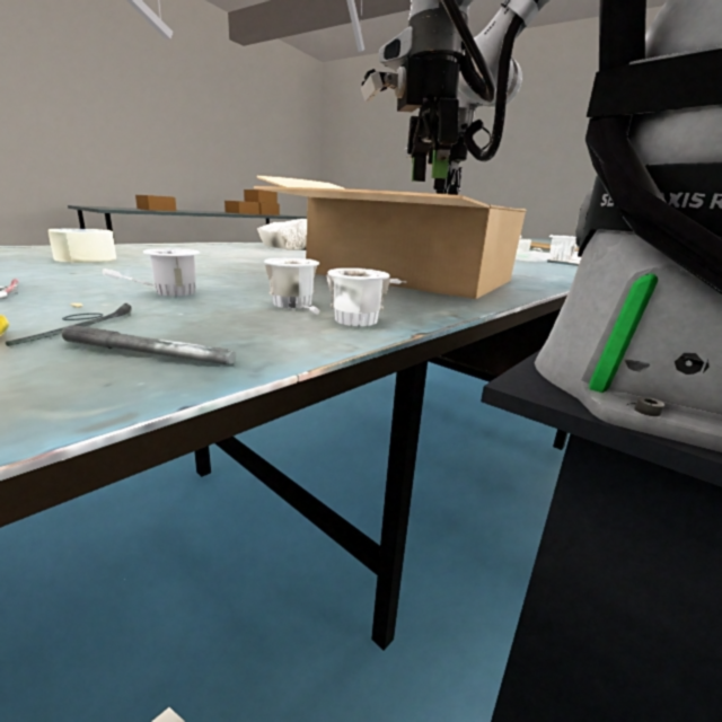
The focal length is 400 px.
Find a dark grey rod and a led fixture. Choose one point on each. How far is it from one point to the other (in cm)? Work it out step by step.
Dark grey rod: pixel (202, 351), depth ~ 30.4 cm
Led fixture: pixel (364, 291), depth ~ 41.2 cm
Offset in the image plane ~ 13.9 cm
Depth offset = 41.2 - 30.4 = 10.8 cm
Total distance = sqrt(offset in the image plane**2 + depth offset**2) = sqrt(13.9**2 + 10.8**2) = 17.6 cm
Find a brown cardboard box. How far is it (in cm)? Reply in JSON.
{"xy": [415, 225], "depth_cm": 61.9}
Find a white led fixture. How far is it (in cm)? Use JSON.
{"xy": [170, 280], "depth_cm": 50.3}
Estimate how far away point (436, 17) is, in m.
0.562
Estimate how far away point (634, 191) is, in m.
0.214
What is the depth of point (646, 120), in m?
0.228
